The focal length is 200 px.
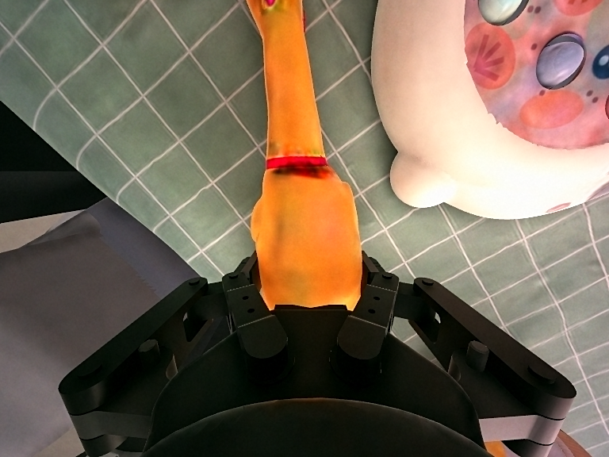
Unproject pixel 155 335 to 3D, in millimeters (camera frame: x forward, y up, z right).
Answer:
(71, -38, -53)

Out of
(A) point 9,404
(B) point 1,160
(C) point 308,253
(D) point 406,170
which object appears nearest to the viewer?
(C) point 308,253

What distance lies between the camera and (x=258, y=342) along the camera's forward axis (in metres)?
0.06

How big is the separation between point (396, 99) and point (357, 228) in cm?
8.5

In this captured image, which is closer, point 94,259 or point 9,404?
point 9,404

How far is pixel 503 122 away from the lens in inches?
4.29

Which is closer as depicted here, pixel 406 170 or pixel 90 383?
pixel 90 383

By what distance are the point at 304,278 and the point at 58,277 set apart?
33.9 cm

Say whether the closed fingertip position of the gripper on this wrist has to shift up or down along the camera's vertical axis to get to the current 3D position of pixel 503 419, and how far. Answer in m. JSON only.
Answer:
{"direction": "down", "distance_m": 0.024}

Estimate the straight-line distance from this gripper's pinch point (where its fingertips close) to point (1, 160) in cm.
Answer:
42.2

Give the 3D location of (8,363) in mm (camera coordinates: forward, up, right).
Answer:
(192, -130, -284)

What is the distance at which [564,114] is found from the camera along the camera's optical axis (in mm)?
107

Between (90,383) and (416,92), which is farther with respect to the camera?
(416,92)

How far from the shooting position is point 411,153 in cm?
14.0

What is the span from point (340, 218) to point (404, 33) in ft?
0.34

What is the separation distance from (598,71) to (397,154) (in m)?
0.10

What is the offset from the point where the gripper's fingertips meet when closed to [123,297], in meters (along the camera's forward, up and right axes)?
(0.139, -0.074, -0.268)

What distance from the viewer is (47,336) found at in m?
0.21

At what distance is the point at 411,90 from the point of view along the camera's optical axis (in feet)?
0.38

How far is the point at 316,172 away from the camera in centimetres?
11.4

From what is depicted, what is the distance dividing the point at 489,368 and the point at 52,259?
42.4cm

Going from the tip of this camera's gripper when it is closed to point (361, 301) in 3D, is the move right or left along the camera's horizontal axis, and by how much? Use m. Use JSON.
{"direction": "right", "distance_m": 0.019}

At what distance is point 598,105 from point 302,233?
0.17 meters

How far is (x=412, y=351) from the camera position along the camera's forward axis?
2.52 inches

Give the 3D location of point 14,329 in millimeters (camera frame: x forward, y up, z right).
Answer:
(199, -101, -289)

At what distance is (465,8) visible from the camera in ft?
0.32

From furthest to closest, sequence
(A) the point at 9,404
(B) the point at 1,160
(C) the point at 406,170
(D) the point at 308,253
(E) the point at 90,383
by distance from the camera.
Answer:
(B) the point at 1,160
(A) the point at 9,404
(C) the point at 406,170
(D) the point at 308,253
(E) the point at 90,383
